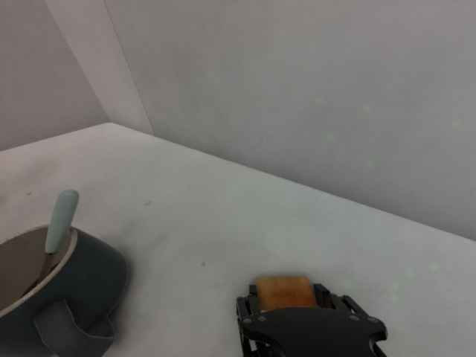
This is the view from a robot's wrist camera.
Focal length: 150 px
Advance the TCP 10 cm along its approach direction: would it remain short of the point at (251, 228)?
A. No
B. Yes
A. No

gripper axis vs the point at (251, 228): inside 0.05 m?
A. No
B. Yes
A. No

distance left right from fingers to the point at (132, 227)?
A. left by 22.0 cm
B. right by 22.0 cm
A. left by 22.0 cm

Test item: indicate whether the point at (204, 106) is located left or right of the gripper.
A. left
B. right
A. left

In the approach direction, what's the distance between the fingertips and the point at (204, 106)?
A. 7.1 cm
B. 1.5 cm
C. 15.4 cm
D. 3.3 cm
A. 7.1 cm

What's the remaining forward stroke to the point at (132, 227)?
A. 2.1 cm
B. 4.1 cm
B. 4.1 cm

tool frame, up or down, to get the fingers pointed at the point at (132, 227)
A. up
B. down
A. up

